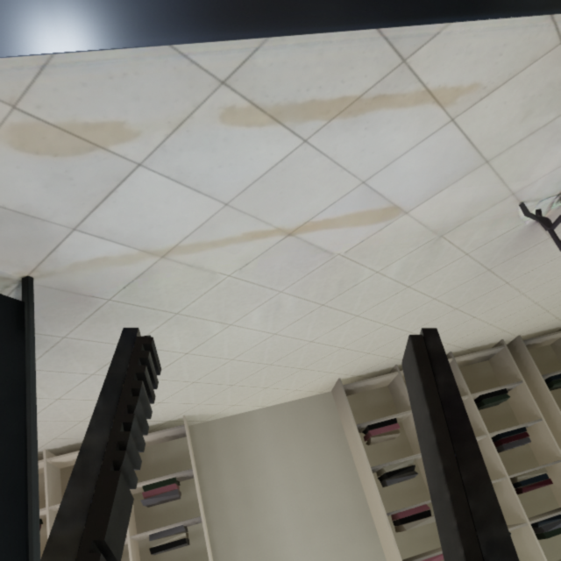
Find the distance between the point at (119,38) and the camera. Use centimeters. 24.6 cm
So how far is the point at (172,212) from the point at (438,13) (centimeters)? 183.5 cm
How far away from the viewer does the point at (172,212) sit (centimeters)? 203.7 cm
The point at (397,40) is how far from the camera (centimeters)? 158.1 cm
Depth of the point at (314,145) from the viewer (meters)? 1.911 m
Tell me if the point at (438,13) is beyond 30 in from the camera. no
